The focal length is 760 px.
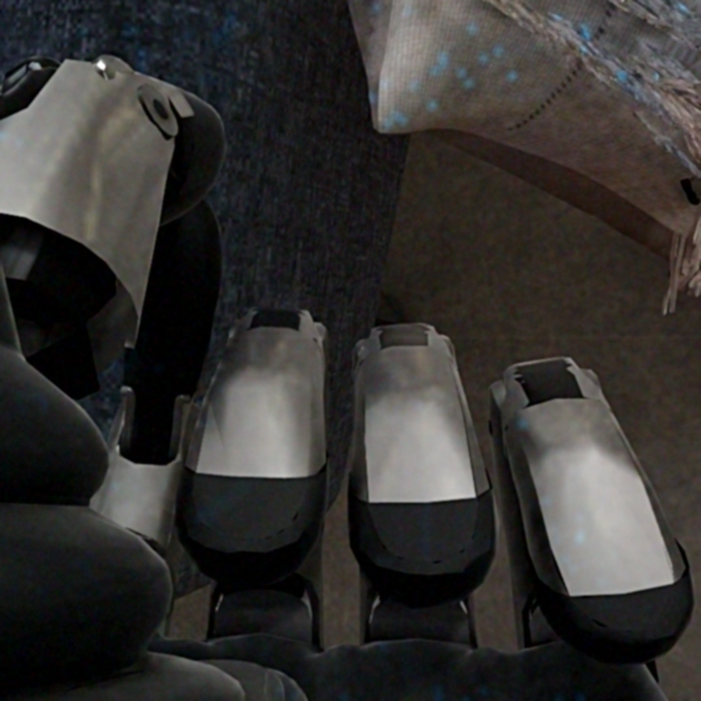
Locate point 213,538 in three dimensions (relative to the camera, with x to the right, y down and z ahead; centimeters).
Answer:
(-1.1, 1.5, 5.9)

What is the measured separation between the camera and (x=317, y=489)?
0.211 ft

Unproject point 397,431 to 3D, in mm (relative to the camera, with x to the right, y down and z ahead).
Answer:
(4, 7, 70)

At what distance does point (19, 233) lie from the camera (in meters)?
0.053

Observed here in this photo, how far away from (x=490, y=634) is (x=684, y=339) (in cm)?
25.1

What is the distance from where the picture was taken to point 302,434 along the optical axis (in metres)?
0.069

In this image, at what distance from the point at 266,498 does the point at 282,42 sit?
7.44 inches

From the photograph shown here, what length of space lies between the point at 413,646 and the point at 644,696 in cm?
2.9

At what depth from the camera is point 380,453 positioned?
6.8 centimetres

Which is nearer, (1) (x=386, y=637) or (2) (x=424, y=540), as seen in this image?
(2) (x=424, y=540)

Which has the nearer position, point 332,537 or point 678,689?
point 678,689

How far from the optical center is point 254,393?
0.072 metres

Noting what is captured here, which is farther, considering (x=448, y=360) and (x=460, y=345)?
(x=460, y=345)

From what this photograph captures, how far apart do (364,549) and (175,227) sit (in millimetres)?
56

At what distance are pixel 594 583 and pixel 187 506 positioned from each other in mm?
34

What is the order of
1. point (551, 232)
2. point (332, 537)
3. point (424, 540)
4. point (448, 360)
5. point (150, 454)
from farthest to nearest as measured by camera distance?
point (332, 537) > point (551, 232) > point (150, 454) > point (448, 360) > point (424, 540)

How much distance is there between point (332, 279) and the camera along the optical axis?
0.885 feet

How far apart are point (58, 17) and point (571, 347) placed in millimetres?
425

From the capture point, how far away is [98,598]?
0.032 m

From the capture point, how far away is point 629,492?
0.068m

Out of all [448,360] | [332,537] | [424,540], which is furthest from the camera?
[332,537]

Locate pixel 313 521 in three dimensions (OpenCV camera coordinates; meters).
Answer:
(-0.003, 0.014, 0.062)

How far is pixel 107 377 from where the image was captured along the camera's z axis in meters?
0.198
